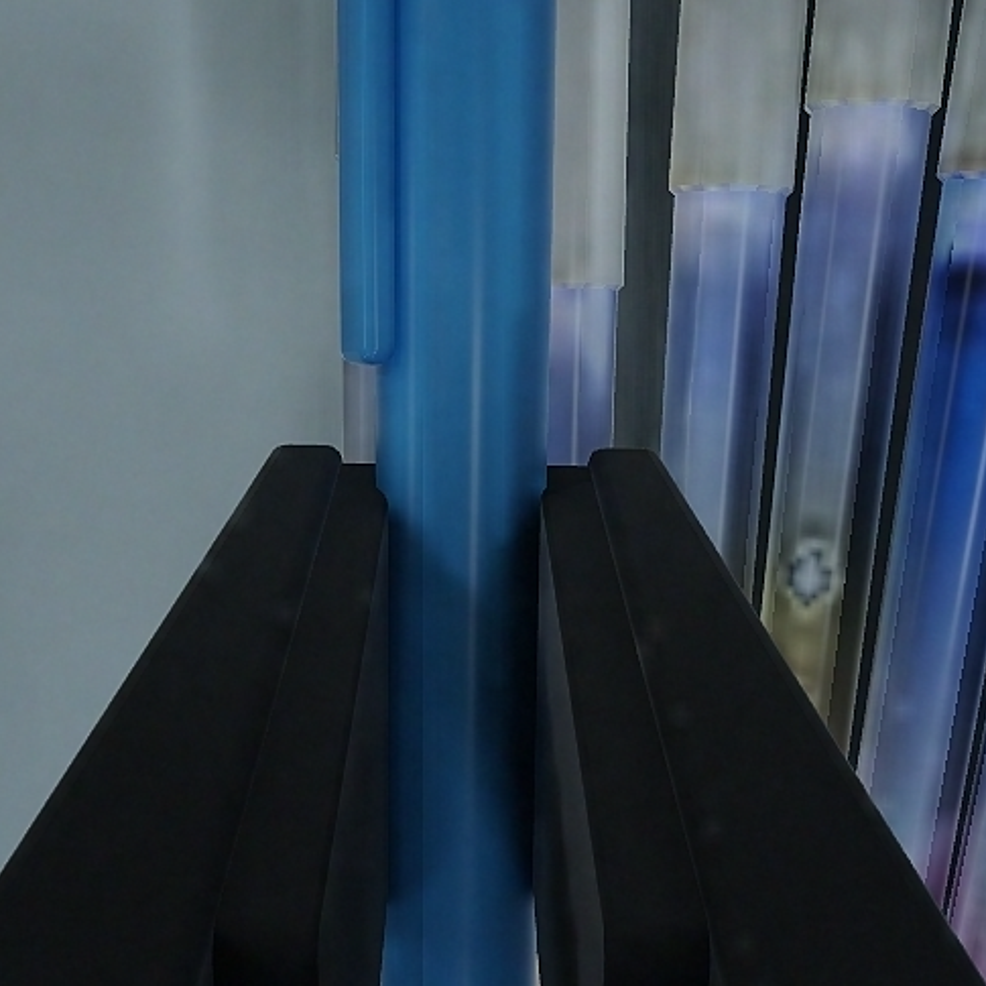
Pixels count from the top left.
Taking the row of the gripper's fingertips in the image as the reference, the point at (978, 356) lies above it.
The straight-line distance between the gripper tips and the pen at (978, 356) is 0.05 metres.
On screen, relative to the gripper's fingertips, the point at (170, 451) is higher.
